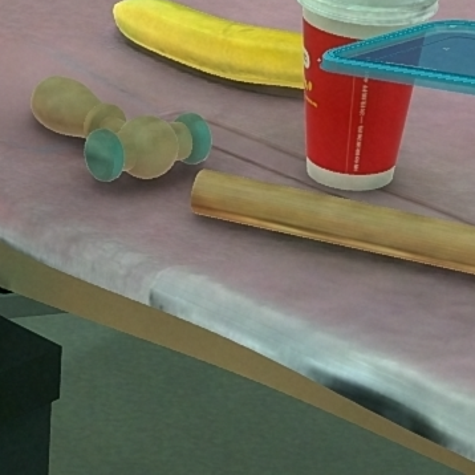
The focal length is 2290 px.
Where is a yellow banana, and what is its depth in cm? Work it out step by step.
Position in the image: (230, 49)
Edges: (202, 70), (215, 17)
Apparent size = sqrt((215 - 202)^2 + (70 - 17)^2) = 55 px
Real size ≈ 3.6 cm
Depth = focal length * real size / apparent size = 2290 * 3.6 / 55 = 149.9 cm
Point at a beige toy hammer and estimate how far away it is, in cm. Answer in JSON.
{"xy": [169, 142], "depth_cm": 131.5}
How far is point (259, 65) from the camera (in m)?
1.460
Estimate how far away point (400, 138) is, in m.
1.347
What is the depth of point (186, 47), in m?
1.483
